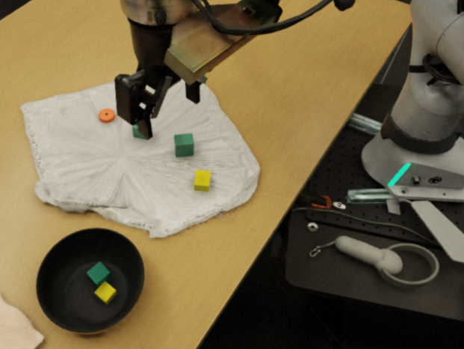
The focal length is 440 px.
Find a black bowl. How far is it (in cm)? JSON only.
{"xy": [122, 259], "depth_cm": 75.2}
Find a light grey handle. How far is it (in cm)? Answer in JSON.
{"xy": [382, 261], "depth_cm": 82.0}
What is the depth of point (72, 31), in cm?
117.1
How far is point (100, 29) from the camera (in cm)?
117.2
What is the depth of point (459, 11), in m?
0.66
